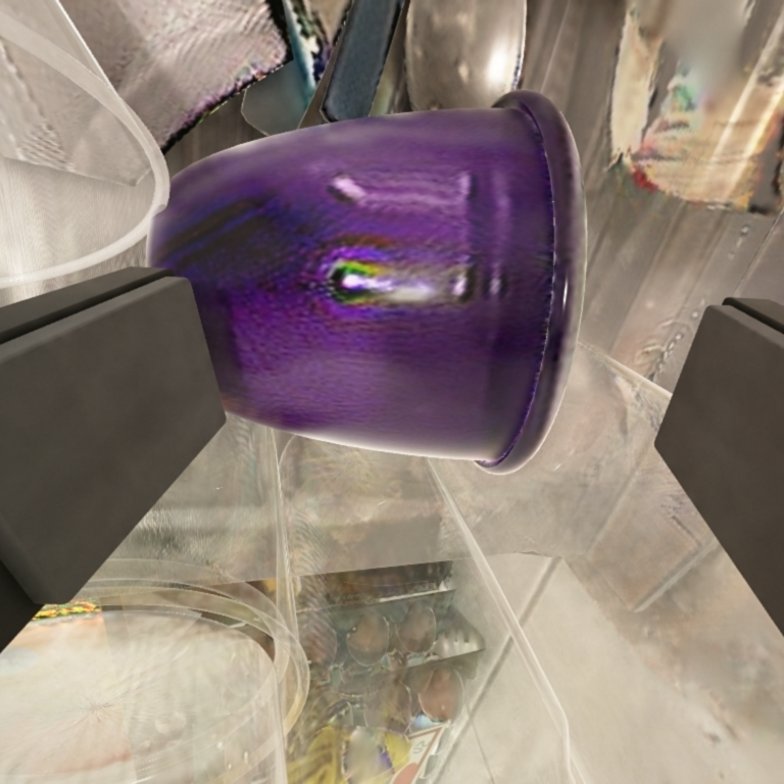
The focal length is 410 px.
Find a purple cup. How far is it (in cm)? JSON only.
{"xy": [407, 234], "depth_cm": 7.2}
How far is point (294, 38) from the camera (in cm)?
10.2
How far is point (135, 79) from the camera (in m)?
0.087
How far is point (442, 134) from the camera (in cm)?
7.9
